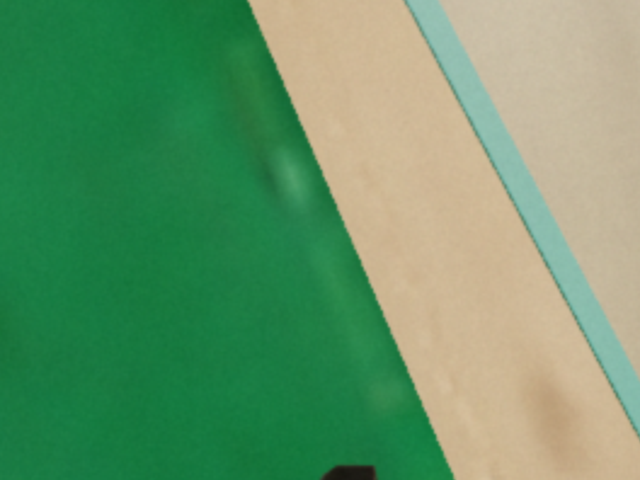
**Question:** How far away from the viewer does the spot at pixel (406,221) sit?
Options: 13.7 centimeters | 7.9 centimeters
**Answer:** 13.7 centimeters

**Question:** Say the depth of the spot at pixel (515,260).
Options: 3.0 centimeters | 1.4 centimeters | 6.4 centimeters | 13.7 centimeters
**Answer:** 13.7 centimeters

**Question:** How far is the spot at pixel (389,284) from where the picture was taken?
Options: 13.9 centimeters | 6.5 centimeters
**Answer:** 13.9 centimeters

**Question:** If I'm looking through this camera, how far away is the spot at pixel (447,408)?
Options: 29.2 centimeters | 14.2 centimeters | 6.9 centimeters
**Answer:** 14.2 centimeters

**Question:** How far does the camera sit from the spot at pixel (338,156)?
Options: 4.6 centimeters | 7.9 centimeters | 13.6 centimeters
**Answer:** 13.6 centimeters

